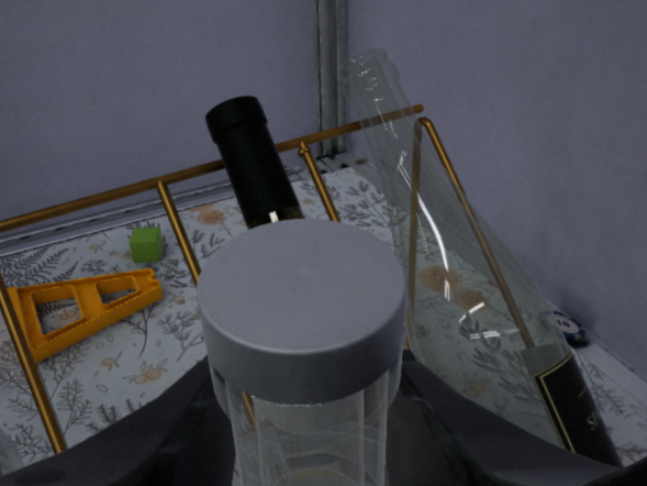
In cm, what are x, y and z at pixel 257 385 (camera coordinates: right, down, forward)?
(-1.0, 2.1, 9.3)

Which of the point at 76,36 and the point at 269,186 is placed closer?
the point at 269,186

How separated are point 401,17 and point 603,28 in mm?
260

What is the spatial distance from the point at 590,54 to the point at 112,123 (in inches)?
20.35

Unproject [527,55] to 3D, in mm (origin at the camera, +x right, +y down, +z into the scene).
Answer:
(164, -151, 526)

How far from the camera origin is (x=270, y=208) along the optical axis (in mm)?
313

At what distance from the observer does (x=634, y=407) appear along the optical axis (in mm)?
463

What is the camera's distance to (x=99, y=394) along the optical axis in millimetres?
487

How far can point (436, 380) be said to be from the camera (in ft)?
0.37

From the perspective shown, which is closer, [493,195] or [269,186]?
[269,186]

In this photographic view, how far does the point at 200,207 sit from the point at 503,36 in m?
0.36

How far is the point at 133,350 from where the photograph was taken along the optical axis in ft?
1.73

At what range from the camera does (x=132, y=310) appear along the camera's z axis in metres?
0.56

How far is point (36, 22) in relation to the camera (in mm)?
662

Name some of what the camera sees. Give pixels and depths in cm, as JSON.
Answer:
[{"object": "green block", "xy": [144, 249], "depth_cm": 62.2}, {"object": "gold wire rack", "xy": [51, 427], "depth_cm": 27.6}]

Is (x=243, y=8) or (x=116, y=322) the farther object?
(x=243, y=8)

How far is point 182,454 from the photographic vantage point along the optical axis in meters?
0.08

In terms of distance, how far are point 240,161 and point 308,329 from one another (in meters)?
0.24
